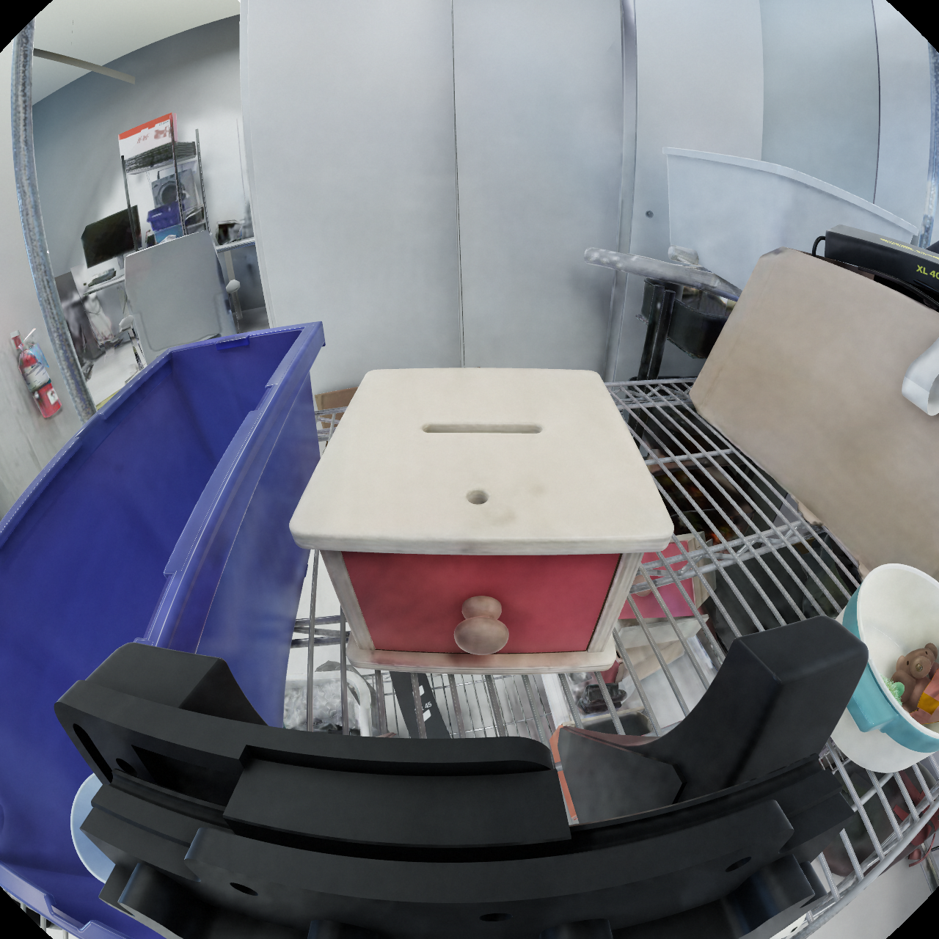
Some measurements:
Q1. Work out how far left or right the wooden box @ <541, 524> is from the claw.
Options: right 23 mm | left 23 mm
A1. right 23 mm

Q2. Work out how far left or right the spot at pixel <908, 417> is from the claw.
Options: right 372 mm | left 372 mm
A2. right 372 mm

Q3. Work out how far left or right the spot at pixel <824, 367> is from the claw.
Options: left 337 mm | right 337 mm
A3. right 337 mm

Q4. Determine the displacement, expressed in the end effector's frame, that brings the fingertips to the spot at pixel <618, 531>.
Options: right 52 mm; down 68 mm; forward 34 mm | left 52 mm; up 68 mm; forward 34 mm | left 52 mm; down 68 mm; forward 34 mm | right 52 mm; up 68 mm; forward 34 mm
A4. right 52 mm; up 68 mm; forward 34 mm

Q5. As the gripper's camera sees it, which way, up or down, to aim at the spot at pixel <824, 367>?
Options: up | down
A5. up

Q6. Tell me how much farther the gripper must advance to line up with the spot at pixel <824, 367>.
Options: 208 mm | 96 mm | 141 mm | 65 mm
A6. 208 mm

